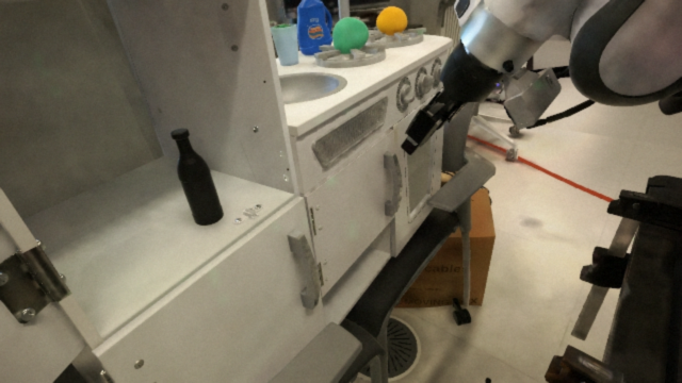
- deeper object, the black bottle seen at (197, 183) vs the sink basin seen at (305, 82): the sink basin
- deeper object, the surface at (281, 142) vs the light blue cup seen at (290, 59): the light blue cup seen at (290, 59)
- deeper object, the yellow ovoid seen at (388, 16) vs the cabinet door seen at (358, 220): the yellow ovoid
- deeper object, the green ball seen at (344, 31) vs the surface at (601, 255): the green ball seen at (344, 31)
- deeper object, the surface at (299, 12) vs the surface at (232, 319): the surface at (299, 12)
